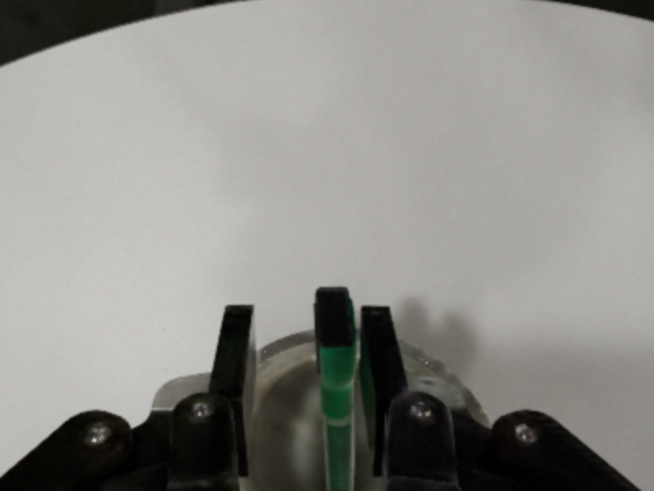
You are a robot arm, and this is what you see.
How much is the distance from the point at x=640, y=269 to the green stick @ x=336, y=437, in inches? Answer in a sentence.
It's about 6.3 inches.

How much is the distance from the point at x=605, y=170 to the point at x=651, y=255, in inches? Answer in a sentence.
It's about 1.6 inches.

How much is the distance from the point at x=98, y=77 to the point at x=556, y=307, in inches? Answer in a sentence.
It's about 9.1 inches.

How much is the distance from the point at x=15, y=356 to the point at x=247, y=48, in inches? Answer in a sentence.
It's about 6.8 inches.

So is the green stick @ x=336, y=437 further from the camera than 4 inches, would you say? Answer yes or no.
yes

